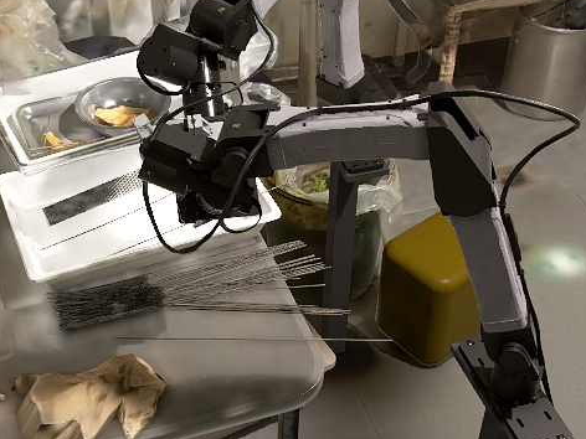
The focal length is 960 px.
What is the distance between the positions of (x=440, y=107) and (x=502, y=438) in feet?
1.673

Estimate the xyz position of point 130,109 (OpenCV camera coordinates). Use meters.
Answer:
(-0.299, -0.203, 1.760)

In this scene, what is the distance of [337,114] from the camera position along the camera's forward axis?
1054 millimetres

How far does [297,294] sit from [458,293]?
0.419 meters

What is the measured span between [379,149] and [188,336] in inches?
18.75

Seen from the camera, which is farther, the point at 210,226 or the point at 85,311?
the point at 210,226

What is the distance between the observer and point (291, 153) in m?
1.064

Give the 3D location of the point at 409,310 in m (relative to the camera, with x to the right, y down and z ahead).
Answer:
(0.243, 0.191, 2.008)

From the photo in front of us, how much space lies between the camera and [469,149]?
1.021m

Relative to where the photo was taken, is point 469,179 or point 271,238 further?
point 271,238

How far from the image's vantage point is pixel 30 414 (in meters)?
1.229

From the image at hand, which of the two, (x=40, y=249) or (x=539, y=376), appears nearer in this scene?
(x=539, y=376)

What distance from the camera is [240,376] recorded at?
4.332 ft

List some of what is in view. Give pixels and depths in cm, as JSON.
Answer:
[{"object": "beige jagged chunk", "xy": [108, 392], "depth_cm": 125.8}]

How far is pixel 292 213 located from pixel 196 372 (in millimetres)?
759

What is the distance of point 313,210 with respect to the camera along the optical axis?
2.005 m

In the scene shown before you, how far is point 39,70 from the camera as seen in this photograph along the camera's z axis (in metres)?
1.776

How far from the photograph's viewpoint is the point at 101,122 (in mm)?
1746
